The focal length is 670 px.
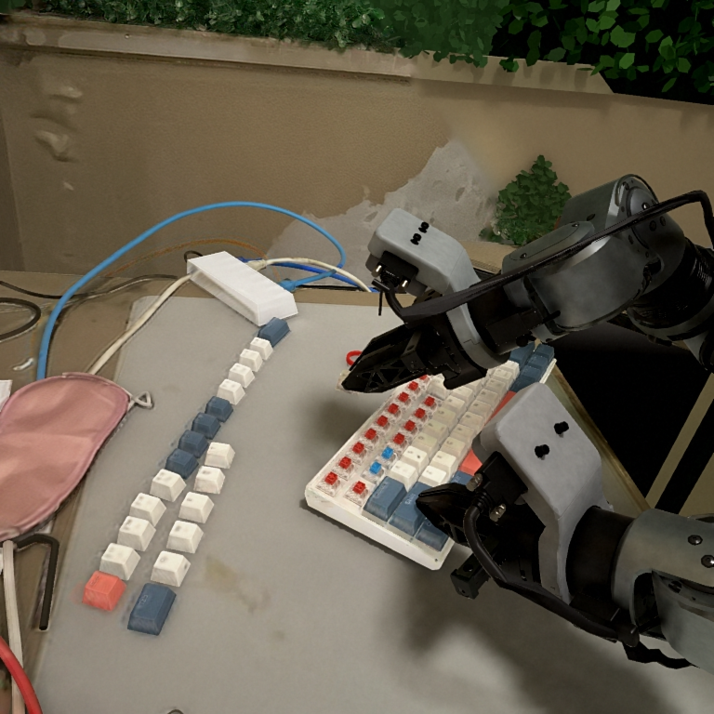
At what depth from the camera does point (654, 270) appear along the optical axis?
1.425 feet

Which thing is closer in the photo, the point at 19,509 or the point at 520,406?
the point at 520,406

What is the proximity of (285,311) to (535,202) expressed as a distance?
494 mm

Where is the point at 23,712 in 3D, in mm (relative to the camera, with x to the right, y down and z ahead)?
(-160, 171, 320)

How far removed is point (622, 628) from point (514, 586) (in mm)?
55

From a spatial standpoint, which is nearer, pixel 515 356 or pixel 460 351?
pixel 460 351

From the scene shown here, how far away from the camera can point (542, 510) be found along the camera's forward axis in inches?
12.64

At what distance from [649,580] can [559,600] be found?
68 mm

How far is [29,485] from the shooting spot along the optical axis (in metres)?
0.428

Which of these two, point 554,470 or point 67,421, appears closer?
point 554,470

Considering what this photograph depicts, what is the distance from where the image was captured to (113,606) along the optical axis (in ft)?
1.236

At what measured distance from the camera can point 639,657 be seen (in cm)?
30.8

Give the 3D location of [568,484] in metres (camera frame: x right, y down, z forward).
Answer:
(0.103, 0.062, 0.325)

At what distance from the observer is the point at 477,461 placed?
1.575 ft

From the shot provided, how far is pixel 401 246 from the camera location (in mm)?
403

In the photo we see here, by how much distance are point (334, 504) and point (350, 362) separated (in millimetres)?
192

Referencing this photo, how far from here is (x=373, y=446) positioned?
1.608 feet
